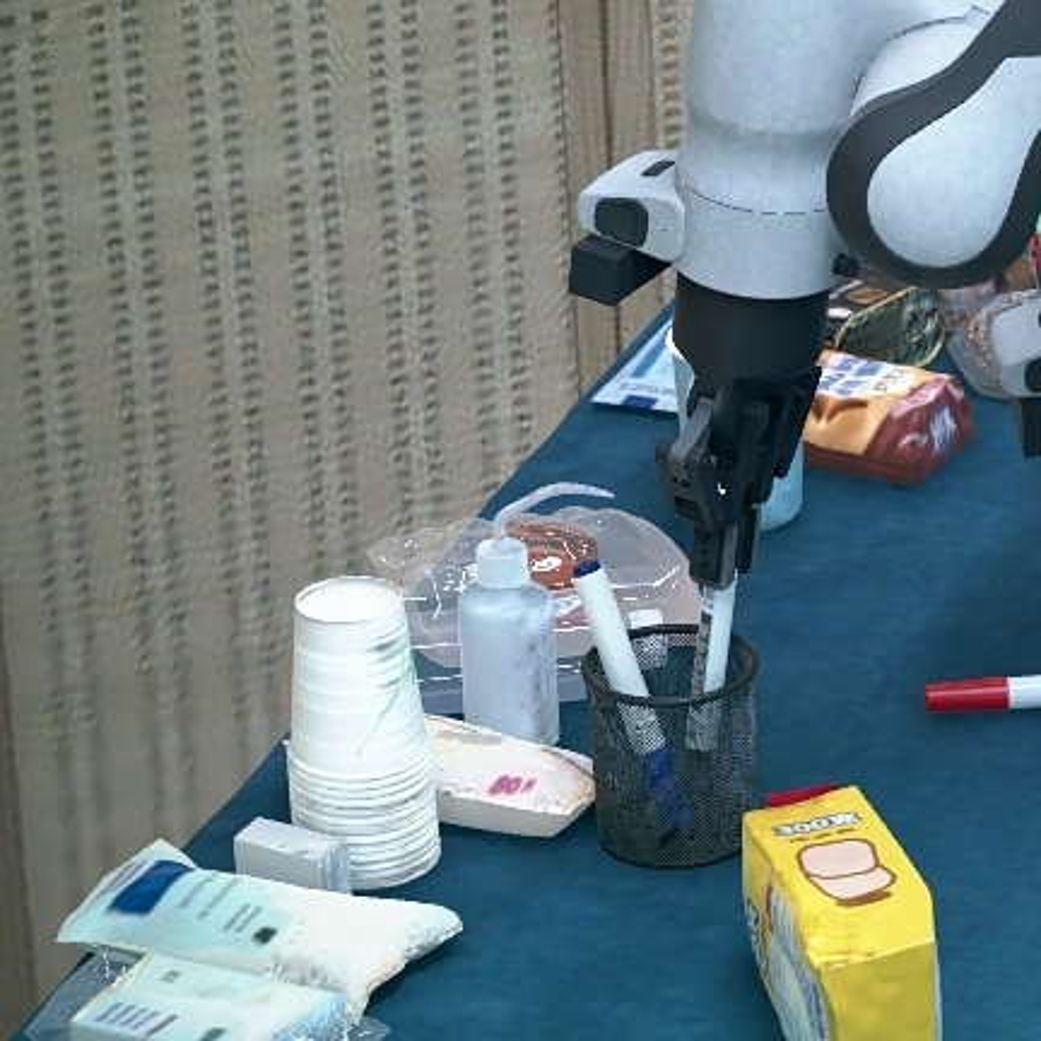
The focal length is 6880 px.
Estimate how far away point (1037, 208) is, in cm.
319.3
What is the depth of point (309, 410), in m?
4.64
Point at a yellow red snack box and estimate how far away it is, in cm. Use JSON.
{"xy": [839, 938], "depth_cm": 319.2}
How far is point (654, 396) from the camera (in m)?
3.98
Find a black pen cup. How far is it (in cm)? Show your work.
Position in the image: (685, 844)
Opposite edges: (669, 624), (669, 869)
Size in pixels = 869 − 624 = 245 px
Real size ≈ 12.6 cm
Distance from the camera = focal length × real size ÷ size in pixels = 6880 × 12.6 ÷ 245 = 353.8 cm
